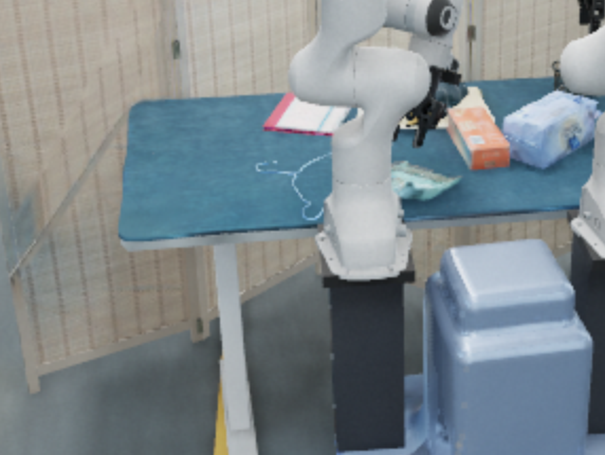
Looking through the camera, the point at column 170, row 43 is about 3.0m away.
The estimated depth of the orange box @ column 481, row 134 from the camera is 2.6m.
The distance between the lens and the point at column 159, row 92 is 3.0m.
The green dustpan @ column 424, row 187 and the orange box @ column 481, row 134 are 0.3m apart.
